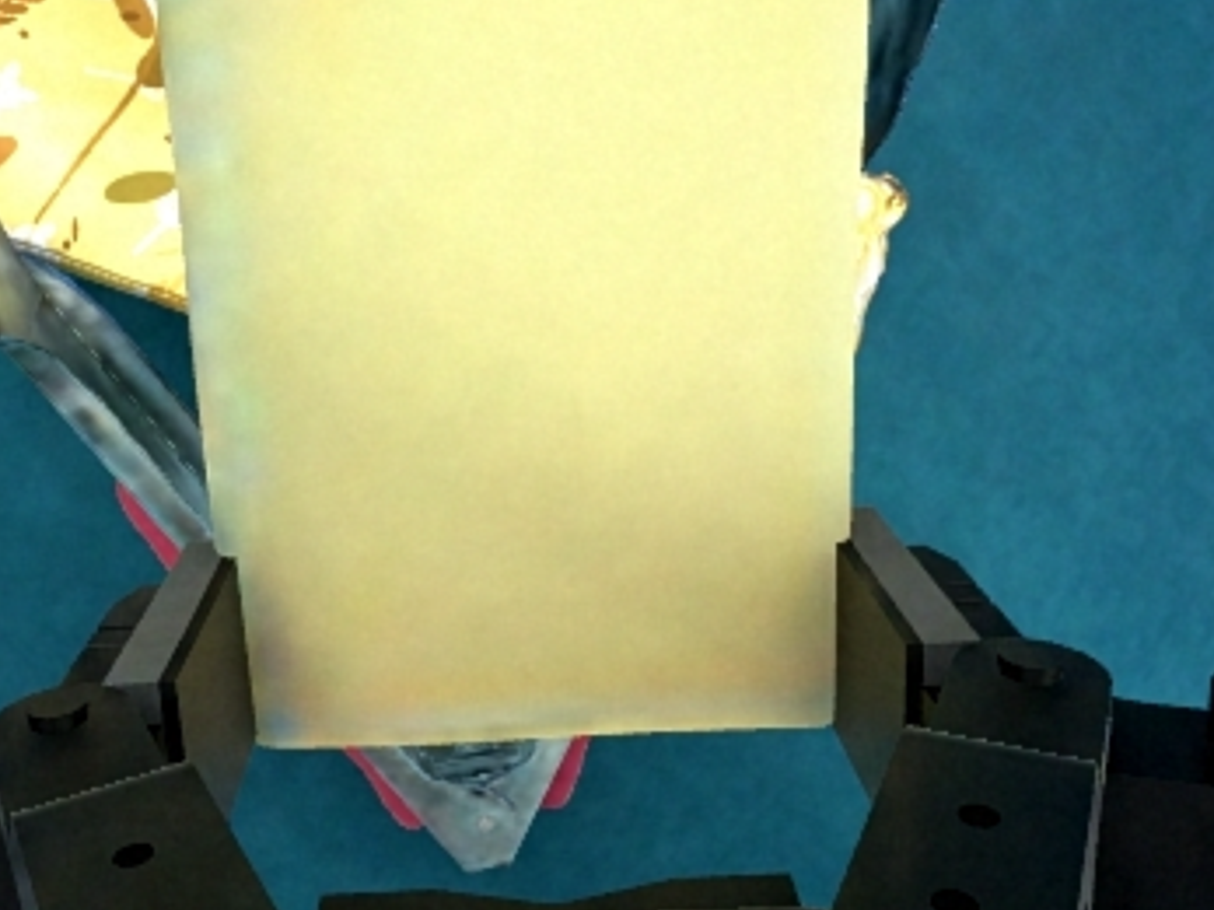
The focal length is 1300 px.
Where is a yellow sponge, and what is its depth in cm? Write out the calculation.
Location: (572, 355)
Opposite edges: (185, 295), (856, 220)
Apparent size = sqrt((856 - 185)**2 + (295 - 220)**2) = 675 px
True size ~ 6.8 cm
Depth = focal length * true size / apparent size = 1300 * 6.8 / 675 = 13.1 cm
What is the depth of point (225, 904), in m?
0.07
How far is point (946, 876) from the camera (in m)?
0.07
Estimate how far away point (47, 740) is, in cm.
10.4
